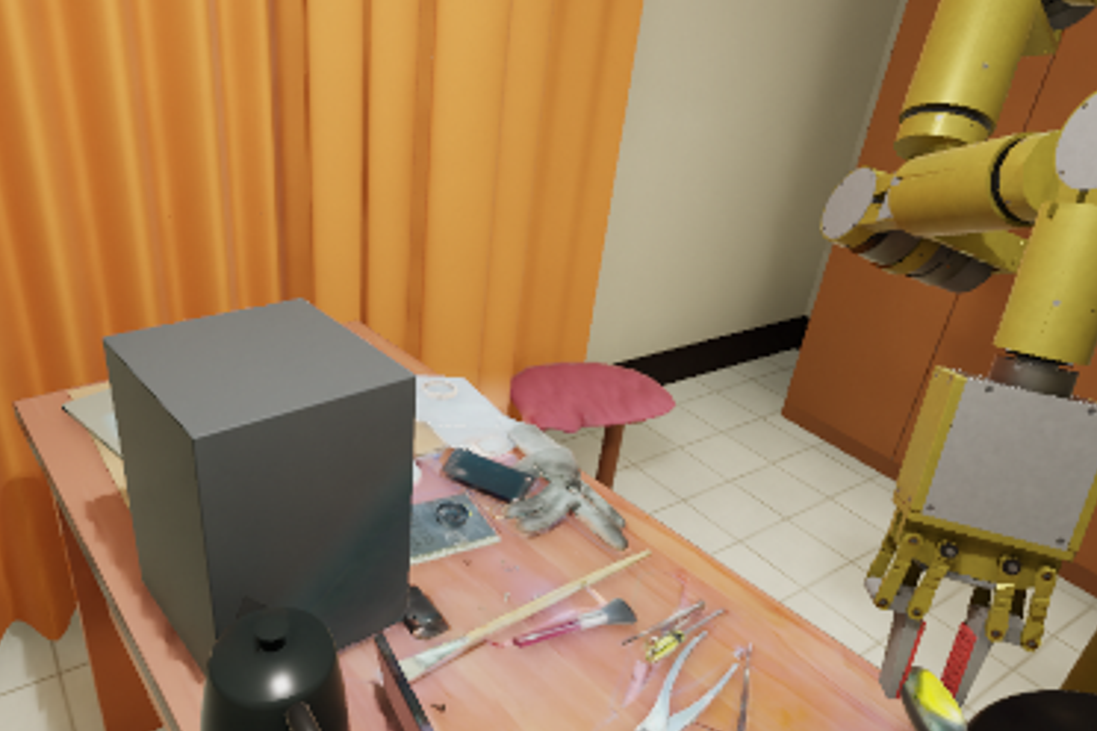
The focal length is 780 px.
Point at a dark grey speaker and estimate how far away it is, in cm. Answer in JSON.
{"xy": [266, 476], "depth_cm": 61.2}
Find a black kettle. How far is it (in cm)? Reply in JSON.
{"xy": [284, 726], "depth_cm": 52.8}
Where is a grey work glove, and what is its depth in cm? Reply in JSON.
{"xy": [552, 467], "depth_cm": 101.2}
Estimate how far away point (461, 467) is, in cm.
101.8
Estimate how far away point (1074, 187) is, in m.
0.454
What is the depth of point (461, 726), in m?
0.693
